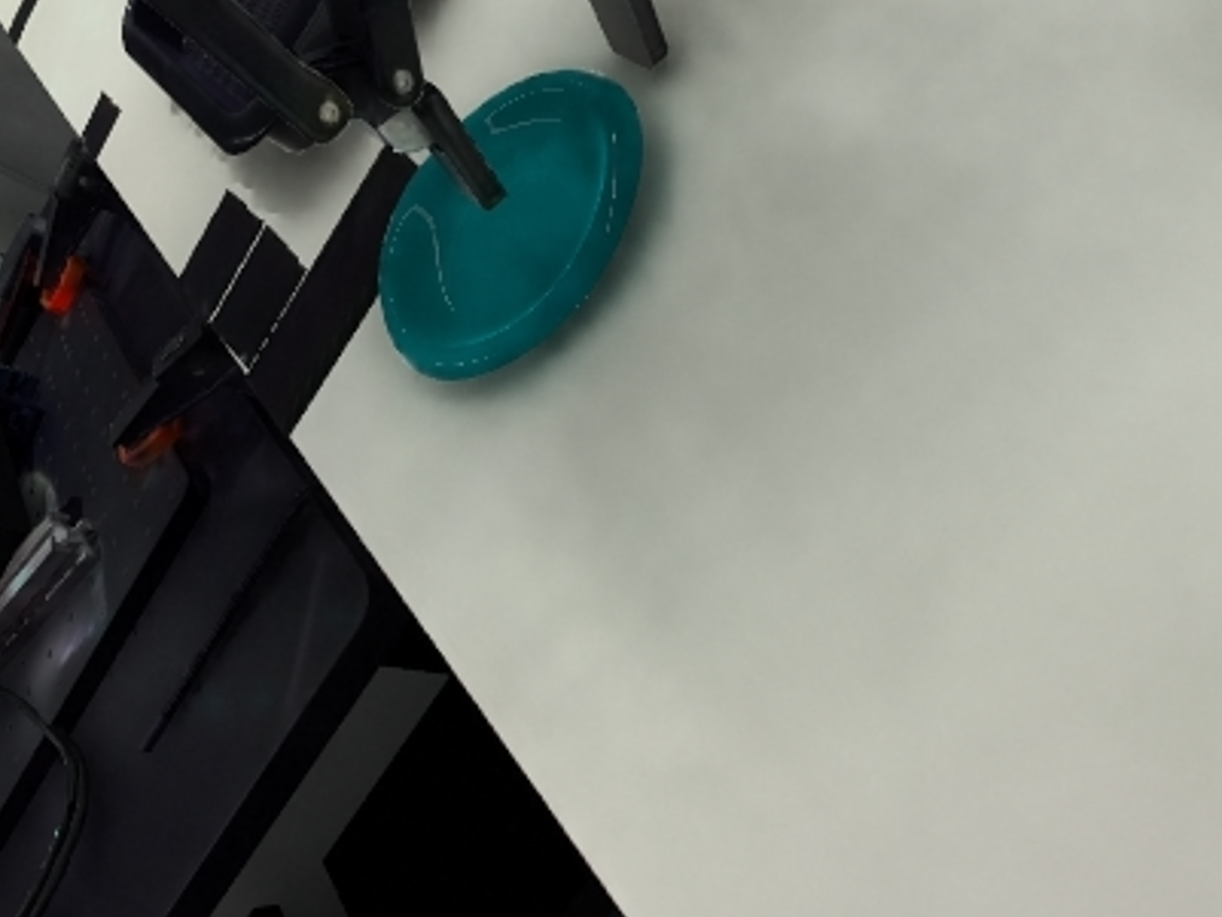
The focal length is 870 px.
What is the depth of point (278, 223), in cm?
36.3
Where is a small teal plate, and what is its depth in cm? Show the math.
Pixel: (501, 281)
Endpoints: (393, 341), (633, 100)
Span in the image = √((633 − 393)² + (341 − 100)²) = 340 px
Physical span ≈ 9.9 cm
Depth = focal length × physical span / span in the image = 870 × 9.9 / 340 = 25.3 cm
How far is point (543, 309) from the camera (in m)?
0.232
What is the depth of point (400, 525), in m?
0.267
